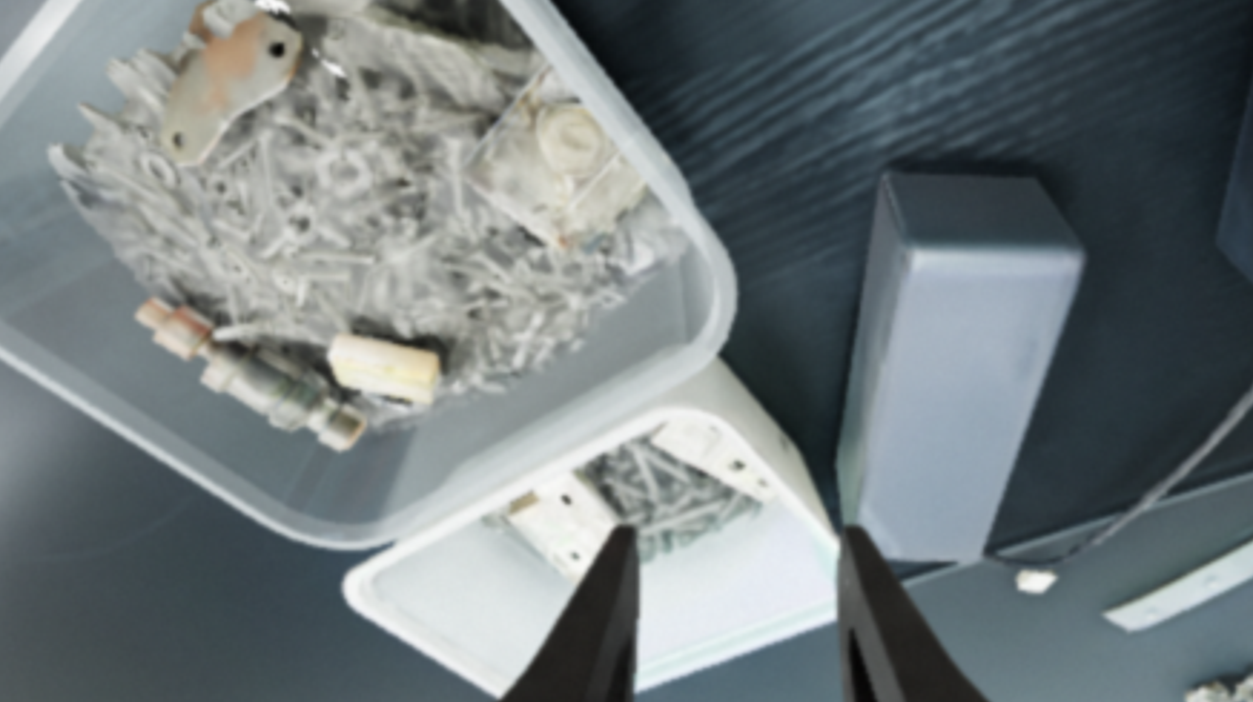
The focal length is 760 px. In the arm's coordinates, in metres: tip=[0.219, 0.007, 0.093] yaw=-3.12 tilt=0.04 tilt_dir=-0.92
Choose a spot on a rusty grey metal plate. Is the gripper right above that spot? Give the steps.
Rusty grey metal plate: pixel (207, 75)
Going straight down, the gripper lands at: (745, 172)
Gap right in the picture ≈ -0.141 m
Gap up in the picture ≈ 0.035 m
Picture right, in the arm's axes = (cos(yaw), sin(yaw)) = (cos(-3.12), sin(-3.12)) = (-1.000, -0.022)
Picture up, in the arm's axes = (-sin(yaw), cos(yaw)) = (0.022, -1.000)
Move = gap right × picture right + gap up × picture up = -0.141 × (-1.000, -0.022) + 0.035 × (0.022, -1.000) = (0.142, -0.032) m
New position = tip + move = (0.219, 0.007) + (0.142, -0.032) = (0.361, -0.025) m
Distance to move = √(0.142² + (-0.032)²) = 0.146 m
Lined up (within 0.02 m)? 0.146 ≥ 0.02, so no
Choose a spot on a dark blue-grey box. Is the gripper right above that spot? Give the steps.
Dark blue-grey box: pixel (913, 462)
Going straight down, the gripper lands at: (745, 172)
Gap right in the picture ≈ 0.055 m
Gap up in the picture ≈ -0.075 m
Picture right, in the arm's axes = (cos(yaw), sin(yaw)) = (cos(-3.12), sin(-3.12)) = (-1.000, -0.022)
Picture up, in the arm's axes = (-sin(yaw), cos(yaw)) = (0.022, -1.000)
Move = gap right × picture right + gap up × picture up = 0.055 × (-1.000, -0.022) + (-0.075) × (0.022, -1.000) = (-0.057, 0.074) m
New position = tip + move = (0.219, 0.007) + (-0.057, 0.074) = (0.162, 0.081) m
Distance to move = √((-0.057)² + 0.074²) = 0.093 m
Lined up (within 0.02 m)? 0.093 ≥ 0.02, so no
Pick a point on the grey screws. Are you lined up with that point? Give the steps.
Grey screws: pixel (480, 342)
Going straight down, the gripper lands at: (745, 172)
Gap right in the picture ≈ -0.087 m
Gap up in the picture ≈ -0.050 m
Picture right, in the arm's axes = (cos(yaw), sin(yaw)) = (cos(-3.12), sin(-3.12)) = (-1.000, -0.022)
Picture up, in the arm's axes = (-sin(yaw), cos(yaw)) = (0.022, -1.000)
Move = gap right × picture right + gap up × picture up = -0.087 × (-1.000, -0.022) + (-0.050) × (0.022, -1.000) = (0.086, 0.052) m
New position = tip + move = (0.219, 0.007) + (0.086, 0.052) = (0.305, 0.059) m
Distance to move = √(0.086² + 0.052²) = 0.100 m
Lined up (within 0.02 m)? 0.100 ≥ 0.02, so no
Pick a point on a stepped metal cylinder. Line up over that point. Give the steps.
Stepped metal cylinder: pixel (242, 365)
Going straight down, the gripper lands at: (745, 172)
Gap right in the picture ≈ -0.165 m
Gap up in the picture ≈ -0.056 m
Picture right, in the arm's axes = (cos(yaw), sin(yaw)) = (cos(-3.12), sin(-3.12)) = (-1.000, -0.022)
Picture up, in the arm's axes = (-sin(yaw), cos(yaw)) = (0.022, -1.000)
Move = gap right × picture right + gap up × picture up = -0.165 × (-1.000, -0.022) + (-0.056) × (0.022, -1.000) = (0.164, 0.060) m
New position = tip + move = (0.219, 0.007) + (0.164, 0.060) = (0.383, 0.067) m
Distance to move = √(0.164² + 0.060²) = 0.175 m
Lined up before the move (within 0.02 m)? 0.175 ≥ 0.02, so no
